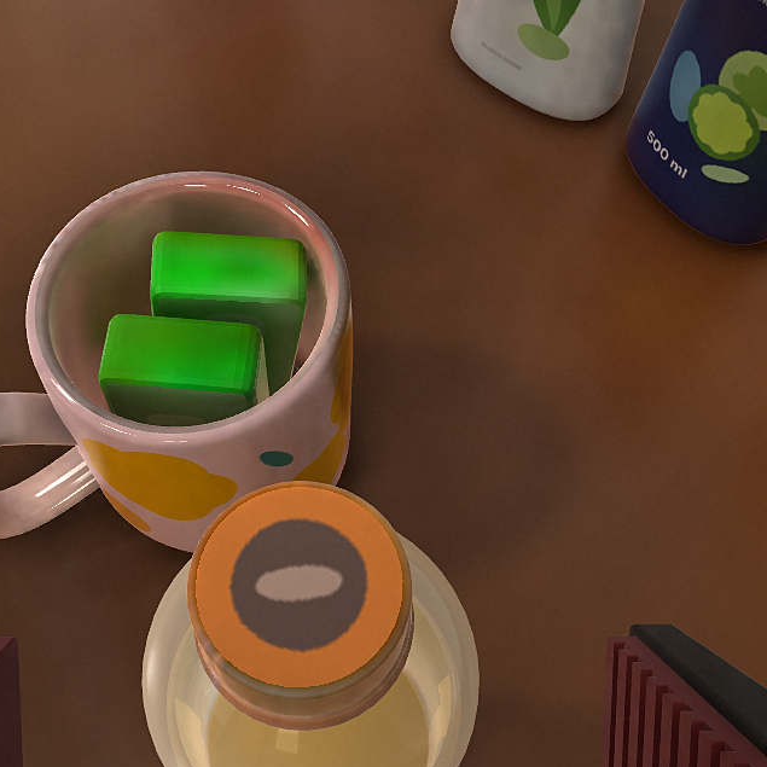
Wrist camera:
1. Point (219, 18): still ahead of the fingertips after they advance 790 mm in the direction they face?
No
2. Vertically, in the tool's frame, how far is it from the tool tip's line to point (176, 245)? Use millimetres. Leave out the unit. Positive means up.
+67
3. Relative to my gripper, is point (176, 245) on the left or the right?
left
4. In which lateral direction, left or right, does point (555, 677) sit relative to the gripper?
right
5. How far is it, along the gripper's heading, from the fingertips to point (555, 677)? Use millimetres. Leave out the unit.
225
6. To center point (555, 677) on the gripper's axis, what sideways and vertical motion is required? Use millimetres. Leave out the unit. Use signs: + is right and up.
[+86, -77]
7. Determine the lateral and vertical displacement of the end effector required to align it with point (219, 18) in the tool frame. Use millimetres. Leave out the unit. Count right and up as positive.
[-41, +188]
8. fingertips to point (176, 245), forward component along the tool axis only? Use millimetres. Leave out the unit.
199
